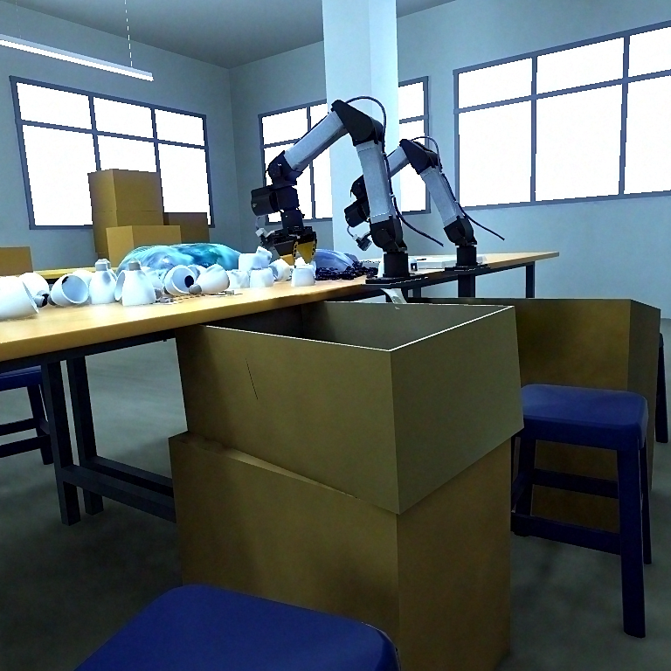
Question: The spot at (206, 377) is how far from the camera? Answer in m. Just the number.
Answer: 1.08

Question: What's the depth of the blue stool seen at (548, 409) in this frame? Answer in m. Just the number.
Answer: 1.26

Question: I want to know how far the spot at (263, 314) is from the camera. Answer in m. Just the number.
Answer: 1.33

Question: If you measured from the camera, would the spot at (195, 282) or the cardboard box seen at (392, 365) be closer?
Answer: cardboard box seen at (392, 365)

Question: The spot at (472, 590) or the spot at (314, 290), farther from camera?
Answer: spot at (314, 290)

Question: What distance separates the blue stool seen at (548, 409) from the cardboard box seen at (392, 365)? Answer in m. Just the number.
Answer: 0.68

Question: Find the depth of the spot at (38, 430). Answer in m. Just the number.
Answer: 2.24

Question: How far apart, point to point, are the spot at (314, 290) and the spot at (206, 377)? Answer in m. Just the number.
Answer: 0.39

